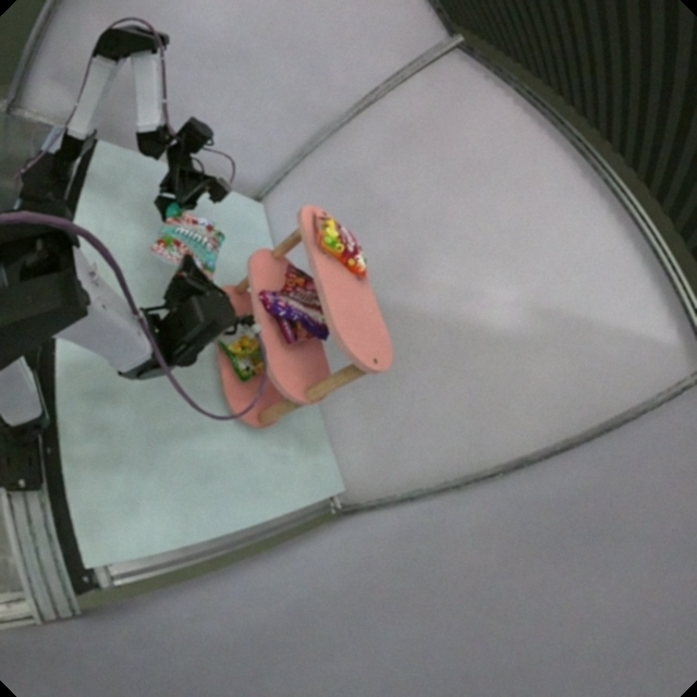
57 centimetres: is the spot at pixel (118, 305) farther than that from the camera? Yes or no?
no

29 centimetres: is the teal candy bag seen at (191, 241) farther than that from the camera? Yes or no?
yes

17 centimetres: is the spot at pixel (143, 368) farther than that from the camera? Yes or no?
yes

